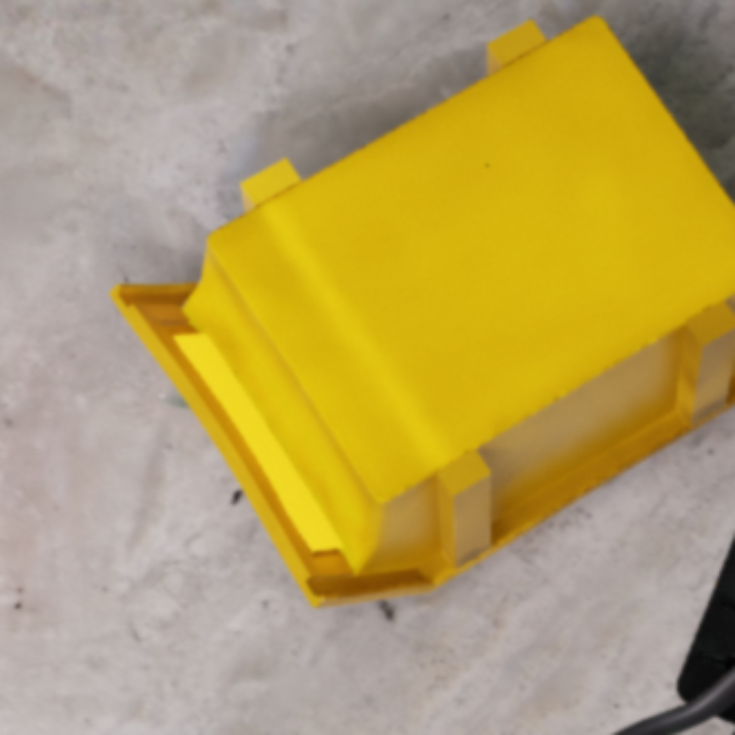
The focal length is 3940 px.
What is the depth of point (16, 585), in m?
1.23
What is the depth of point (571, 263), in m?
1.19
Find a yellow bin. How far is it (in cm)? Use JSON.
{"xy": [500, 225], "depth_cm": 119.1}
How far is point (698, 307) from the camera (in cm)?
118.1
